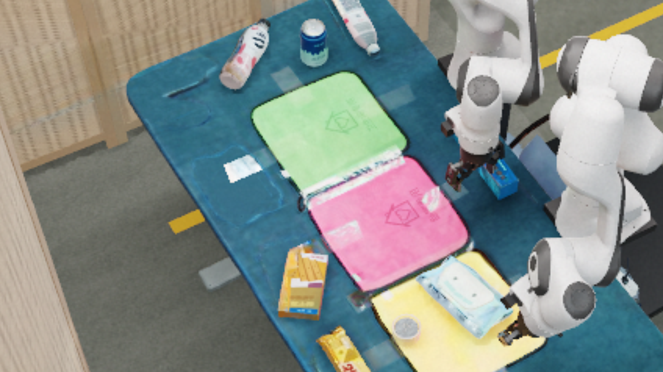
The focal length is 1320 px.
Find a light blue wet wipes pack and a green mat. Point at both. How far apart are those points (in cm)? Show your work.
Light blue wet wipes pack: at (480, 305), depth ≈ 283.3 cm
Green mat: at (329, 155), depth ≈ 311.4 cm
Offset across the image ≈ 48.3 cm
Depth offset = 311.4 - 283.3 = 28.1 cm
Straight-line distance = √(offset across the image² + depth offset²) = √(48.3² + 28.1²) = 55.9 cm
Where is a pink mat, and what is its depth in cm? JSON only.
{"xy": [401, 235], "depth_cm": 299.4}
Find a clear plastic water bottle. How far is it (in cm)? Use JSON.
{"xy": [365, 39], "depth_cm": 328.8}
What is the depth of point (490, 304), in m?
2.844
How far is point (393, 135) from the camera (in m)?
3.166
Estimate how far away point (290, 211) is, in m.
3.012
